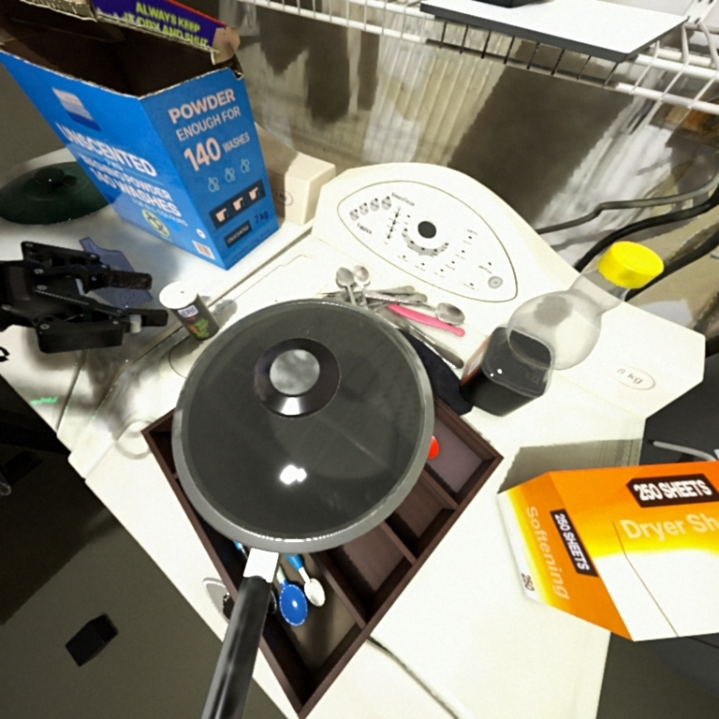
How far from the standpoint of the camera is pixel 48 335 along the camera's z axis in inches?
9.10

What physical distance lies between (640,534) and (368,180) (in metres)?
0.56

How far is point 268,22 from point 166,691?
1914mm

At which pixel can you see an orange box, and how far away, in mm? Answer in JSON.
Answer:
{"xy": [564, 544], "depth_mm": 235}

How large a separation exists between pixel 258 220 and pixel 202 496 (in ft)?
1.67

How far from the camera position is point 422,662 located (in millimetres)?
263

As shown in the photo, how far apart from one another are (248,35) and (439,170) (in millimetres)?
744

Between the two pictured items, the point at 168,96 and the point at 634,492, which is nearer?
the point at 634,492

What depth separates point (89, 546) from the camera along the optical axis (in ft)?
3.27

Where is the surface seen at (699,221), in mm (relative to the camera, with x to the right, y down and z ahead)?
(651, -264, 508)

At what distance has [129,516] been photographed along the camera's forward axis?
361mm

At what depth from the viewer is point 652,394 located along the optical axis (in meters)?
0.39

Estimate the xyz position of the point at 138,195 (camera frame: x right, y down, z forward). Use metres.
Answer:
(-0.371, -0.275, 0.444)

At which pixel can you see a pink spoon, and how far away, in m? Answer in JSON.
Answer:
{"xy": [460, 330], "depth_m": 0.451}

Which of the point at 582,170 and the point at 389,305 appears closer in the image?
the point at 389,305

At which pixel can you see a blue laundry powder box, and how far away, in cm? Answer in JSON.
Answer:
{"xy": [101, 95], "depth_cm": 31.1}

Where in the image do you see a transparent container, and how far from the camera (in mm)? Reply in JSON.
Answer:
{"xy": [533, 344], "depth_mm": 266}

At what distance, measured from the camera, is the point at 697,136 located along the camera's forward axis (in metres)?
0.43

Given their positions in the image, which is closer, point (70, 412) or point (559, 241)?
point (70, 412)

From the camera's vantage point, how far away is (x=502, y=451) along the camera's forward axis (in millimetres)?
368

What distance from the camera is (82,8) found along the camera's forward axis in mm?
242

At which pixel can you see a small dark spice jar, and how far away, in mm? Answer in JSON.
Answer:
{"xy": [180, 300], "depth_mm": 341}
